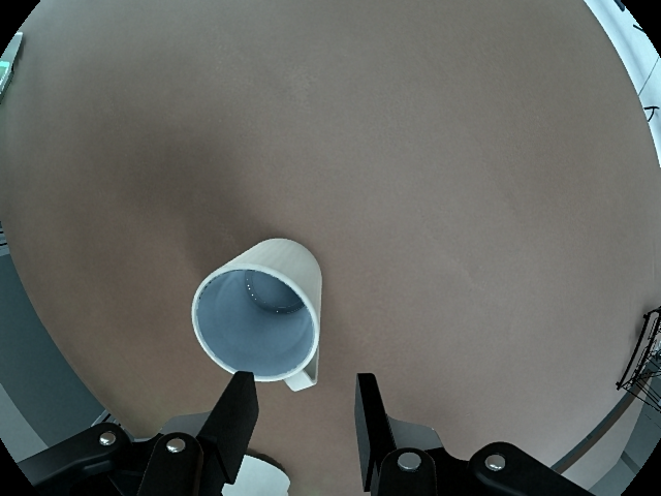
The white cup located at <259, 292> or pixel <421, 479>: which one is nearer the camera? Tell me briefly.
Answer:
Going with pixel <421, 479>.
Estimate how far from the lens pixel <251, 412> is. (Unit: cm) Tell me briefly.
Answer:
Somewhere near 7.7 cm.
In this picture, how far from the camera is pixel <34, 244>? (Unit: cm) Answer in a sentence.
Answer:
I'd say 23.9 cm.
Estimate depth: pixel <247, 453>. (Unit: cm) Answer in a sentence.
Answer:
That's 30.3 cm.
Pixel <354, 283> — depth? (Unit: cm) Tell me briefly.
Answer:
Roughly 24.9 cm from the viewpoint.
